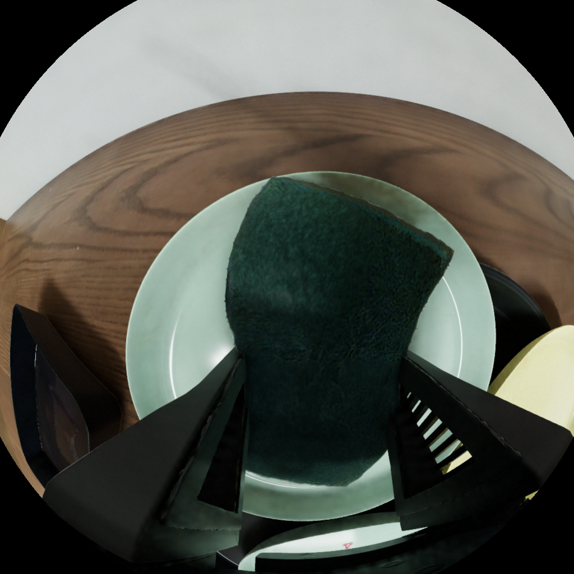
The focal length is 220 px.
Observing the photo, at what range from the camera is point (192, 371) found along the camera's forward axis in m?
0.097

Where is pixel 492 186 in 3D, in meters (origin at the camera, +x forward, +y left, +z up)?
(0.124, -0.184, 0.090)

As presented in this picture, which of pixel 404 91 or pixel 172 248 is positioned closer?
pixel 172 248

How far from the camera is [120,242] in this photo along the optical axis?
0.472ft

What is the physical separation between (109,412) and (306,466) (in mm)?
142

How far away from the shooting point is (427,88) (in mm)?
121

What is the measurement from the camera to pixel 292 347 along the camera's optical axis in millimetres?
65

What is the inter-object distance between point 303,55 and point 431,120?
13.1cm

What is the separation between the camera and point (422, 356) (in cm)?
9.7

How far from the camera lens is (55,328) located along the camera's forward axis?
0.141 metres

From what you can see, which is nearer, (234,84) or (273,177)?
(273,177)

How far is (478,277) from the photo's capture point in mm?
79

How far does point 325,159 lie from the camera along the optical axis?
0.138 meters

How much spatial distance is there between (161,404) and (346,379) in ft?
0.306

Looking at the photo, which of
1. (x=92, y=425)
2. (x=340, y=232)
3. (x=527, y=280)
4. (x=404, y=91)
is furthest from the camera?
(x=404, y=91)

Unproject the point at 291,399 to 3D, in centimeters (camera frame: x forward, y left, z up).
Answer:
(6.7, -0.2, -3.7)

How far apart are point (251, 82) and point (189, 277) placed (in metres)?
0.188
